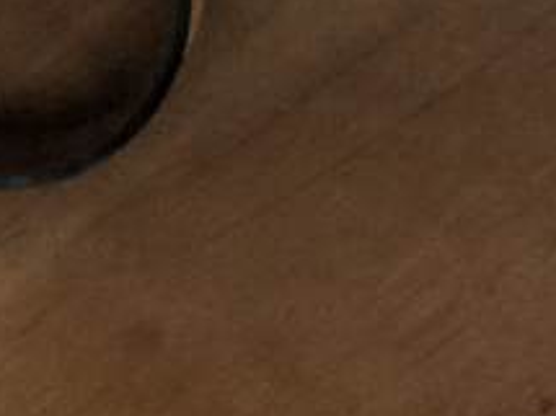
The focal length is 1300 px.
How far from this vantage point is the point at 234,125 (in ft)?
0.965

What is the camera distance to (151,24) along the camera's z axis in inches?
11.04

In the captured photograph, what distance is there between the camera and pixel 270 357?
0.328m

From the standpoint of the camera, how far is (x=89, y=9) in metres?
0.278

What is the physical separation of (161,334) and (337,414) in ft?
0.170

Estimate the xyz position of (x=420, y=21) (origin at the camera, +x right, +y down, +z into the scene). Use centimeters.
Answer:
(3.1, -4.1, 28.5)

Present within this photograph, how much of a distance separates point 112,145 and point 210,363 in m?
0.079

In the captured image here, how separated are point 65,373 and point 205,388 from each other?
0.035 m

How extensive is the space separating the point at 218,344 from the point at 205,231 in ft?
0.109

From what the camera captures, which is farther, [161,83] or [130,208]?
[130,208]

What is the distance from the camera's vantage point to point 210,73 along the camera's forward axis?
11.31 inches

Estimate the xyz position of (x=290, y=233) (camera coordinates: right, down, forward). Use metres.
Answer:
(0.003, 0.006, 0.310)

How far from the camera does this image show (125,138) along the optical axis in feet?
0.882

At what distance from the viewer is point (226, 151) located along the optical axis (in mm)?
297

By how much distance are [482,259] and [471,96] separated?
0.044 m

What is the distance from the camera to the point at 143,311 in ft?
1.043

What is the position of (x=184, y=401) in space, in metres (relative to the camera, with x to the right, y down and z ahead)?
(-0.024, 0.049, 0.333)

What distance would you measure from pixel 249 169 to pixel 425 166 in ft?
0.134

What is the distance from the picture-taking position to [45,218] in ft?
0.993
